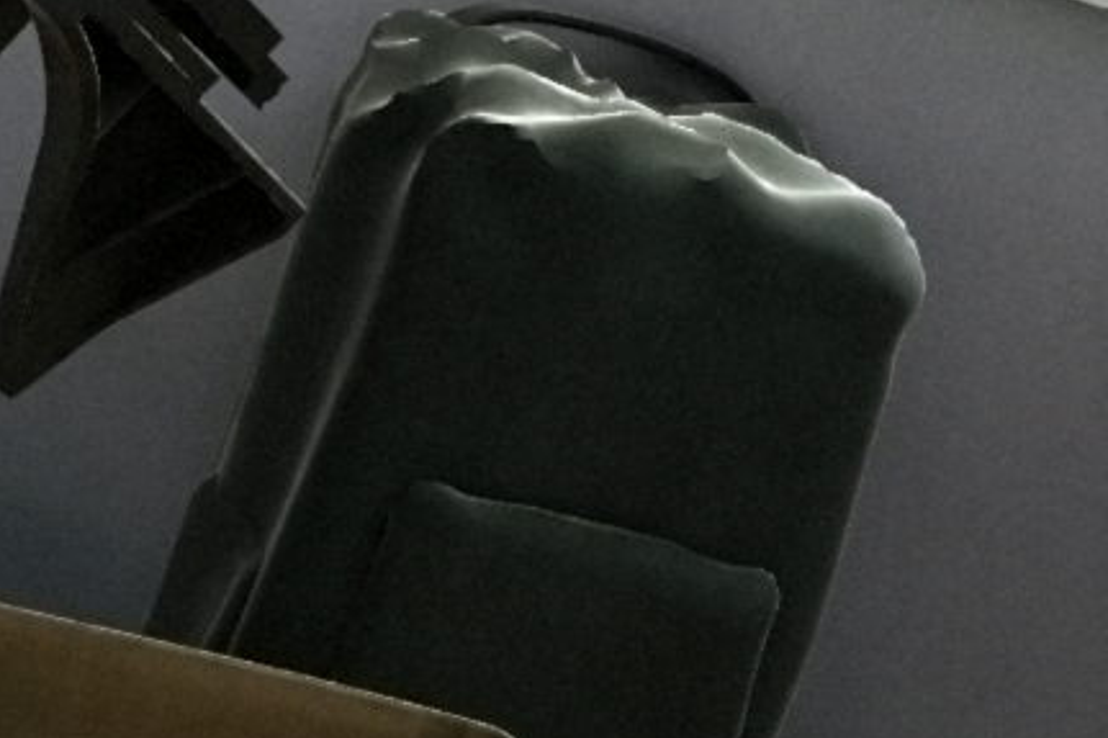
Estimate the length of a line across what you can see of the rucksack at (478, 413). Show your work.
Real size ≈ 32.4 cm
Endpoints: (260, 334), (842, 546)
Size in pixels = sqrt((842 - 260)^2 + (546 - 334)^2) = 619 px
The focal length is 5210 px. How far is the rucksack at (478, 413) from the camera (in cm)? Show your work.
Distance from the camera = focal length * real size / size in pixels = 5210 * 32.4 / 619 = 272.7 cm
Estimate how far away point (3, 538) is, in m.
3.02
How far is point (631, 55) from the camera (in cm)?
287.4
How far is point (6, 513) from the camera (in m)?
3.01
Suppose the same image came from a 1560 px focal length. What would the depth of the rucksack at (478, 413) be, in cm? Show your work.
Distance from the camera = focal length * real size / size in pixels = 1560 * 32.4 / 619 = 81.7 cm
